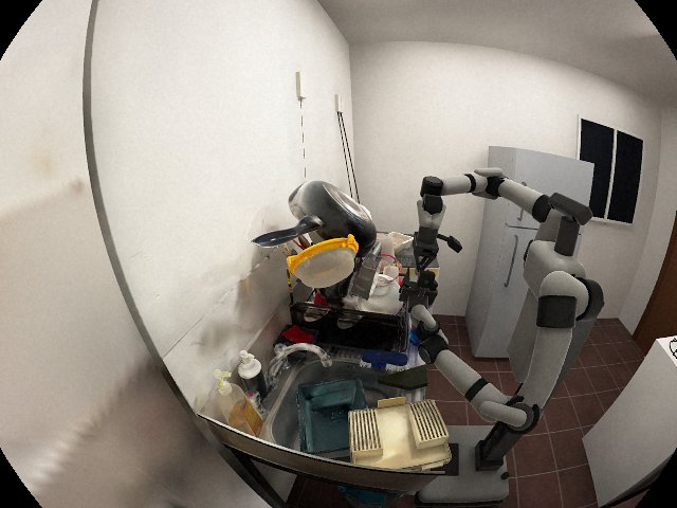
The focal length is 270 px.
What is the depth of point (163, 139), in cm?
40.1
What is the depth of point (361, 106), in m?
1.920
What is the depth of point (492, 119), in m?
1.679
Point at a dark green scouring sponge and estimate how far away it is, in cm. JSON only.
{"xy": [398, 380], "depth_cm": 76.8}
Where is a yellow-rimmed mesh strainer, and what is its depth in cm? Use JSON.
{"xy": [332, 265], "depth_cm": 59.8}
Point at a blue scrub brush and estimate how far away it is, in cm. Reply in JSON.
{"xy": [398, 361], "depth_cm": 80.8}
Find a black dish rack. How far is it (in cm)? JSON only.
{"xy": [381, 339], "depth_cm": 89.6}
